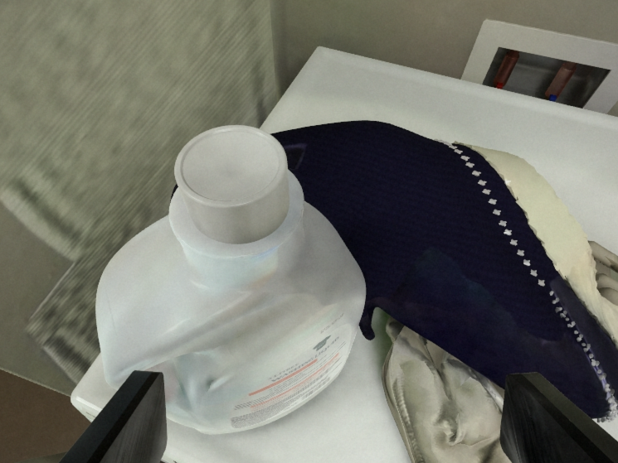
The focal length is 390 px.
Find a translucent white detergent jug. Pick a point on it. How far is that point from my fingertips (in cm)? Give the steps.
Where the fingertips would meet: at (330, 379), depth ≈ 11.1 cm
Translucent white detergent jug: at (173, 287), depth ≈ 19.1 cm
Ahead = object depth − fingertip depth = 19.1 − 11.1 = 8.0 cm
Right of the fingertips ≈ -7.1 cm
Down from the fingertips ≈ -1.4 cm
Straight-line distance = √(ahead² + right² + down²) = √(8.0² + (-7.1)² + (-1.4)²) = 10.8 cm
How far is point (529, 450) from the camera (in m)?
0.086
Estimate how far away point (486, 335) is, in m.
0.305
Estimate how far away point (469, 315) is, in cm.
30.4
